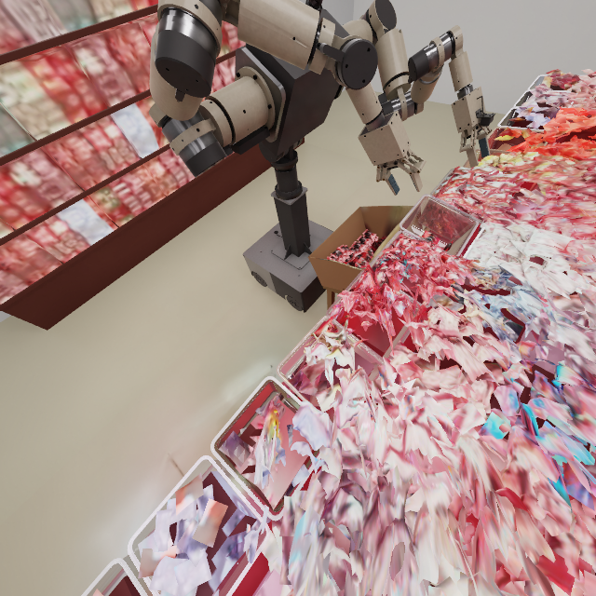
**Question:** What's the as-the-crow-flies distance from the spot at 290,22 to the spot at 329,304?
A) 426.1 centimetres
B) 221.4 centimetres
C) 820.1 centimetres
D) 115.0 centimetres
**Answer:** D

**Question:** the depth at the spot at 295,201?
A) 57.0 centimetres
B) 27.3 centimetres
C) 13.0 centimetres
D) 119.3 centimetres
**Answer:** D

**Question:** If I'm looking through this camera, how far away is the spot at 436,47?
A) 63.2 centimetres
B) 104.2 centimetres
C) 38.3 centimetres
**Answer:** A

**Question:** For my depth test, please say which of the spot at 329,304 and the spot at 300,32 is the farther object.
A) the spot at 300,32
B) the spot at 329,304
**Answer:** B

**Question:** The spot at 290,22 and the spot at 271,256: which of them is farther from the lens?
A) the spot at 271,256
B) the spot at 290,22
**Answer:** A

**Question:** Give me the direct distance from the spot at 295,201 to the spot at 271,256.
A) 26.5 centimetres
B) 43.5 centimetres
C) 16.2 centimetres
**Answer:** B

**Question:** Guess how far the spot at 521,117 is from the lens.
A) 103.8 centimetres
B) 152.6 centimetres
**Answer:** A

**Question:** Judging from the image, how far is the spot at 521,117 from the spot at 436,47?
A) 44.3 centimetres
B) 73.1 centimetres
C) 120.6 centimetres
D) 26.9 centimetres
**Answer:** B

